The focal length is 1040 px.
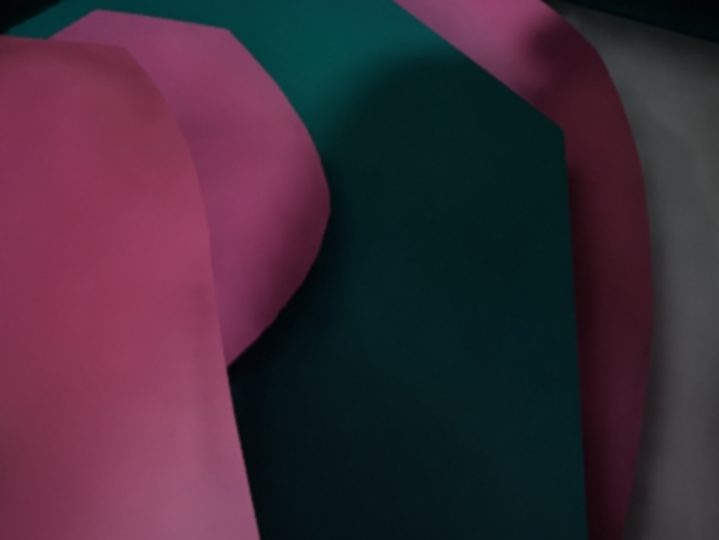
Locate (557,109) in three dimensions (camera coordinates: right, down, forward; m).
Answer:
(0.033, -0.026, 0.171)

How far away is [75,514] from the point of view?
0.252ft

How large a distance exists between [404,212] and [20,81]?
5.4 centimetres

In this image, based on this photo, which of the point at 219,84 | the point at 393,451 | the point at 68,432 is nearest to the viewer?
the point at 68,432

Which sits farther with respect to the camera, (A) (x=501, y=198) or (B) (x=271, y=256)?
(A) (x=501, y=198)

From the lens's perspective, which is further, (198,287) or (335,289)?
(335,289)

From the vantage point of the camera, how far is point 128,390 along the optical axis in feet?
0.273

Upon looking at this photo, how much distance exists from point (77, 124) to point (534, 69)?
0.307 ft

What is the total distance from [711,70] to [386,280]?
9.4 centimetres

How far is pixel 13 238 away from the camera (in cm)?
9.4

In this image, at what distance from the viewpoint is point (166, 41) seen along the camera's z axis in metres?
0.143

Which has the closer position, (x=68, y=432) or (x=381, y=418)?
(x=68, y=432)

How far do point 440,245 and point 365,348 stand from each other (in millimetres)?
20

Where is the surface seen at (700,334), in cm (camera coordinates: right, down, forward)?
(5.2, 1.0, 15.7)

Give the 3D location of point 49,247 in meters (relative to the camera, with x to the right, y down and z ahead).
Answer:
(-0.028, -0.002, 0.093)

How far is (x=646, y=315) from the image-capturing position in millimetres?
151

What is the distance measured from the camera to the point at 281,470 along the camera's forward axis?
115 mm

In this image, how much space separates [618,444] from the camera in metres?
0.137

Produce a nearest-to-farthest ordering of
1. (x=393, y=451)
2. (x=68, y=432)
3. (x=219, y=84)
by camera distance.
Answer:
1. (x=68, y=432)
2. (x=393, y=451)
3. (x=219, y=84)

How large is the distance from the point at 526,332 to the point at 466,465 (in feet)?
0.072

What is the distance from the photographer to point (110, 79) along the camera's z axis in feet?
0.362

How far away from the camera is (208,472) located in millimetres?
79

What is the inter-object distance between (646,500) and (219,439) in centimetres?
7.8
